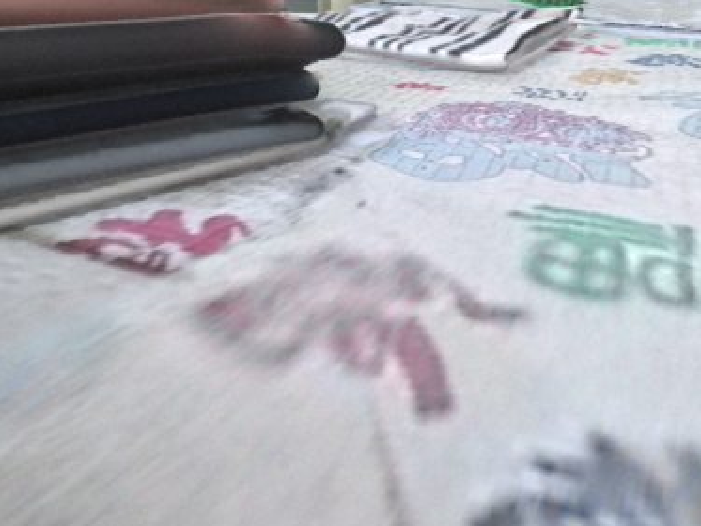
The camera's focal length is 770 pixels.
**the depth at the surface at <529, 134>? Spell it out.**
Forty-six centimetres.

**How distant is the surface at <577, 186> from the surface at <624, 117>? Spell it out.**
Seventeen centimetres.

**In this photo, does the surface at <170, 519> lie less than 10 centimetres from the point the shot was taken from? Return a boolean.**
False

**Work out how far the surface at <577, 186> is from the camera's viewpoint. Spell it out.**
Thirty-eight centimetres.

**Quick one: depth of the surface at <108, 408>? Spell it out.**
Twenty-one centimetres.

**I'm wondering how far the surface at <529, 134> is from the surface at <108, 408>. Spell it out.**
Thirty-three centimetres.

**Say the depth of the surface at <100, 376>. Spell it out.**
Twenty-three centimetres.

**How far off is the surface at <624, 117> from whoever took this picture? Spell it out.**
Fifty-one centimetres.

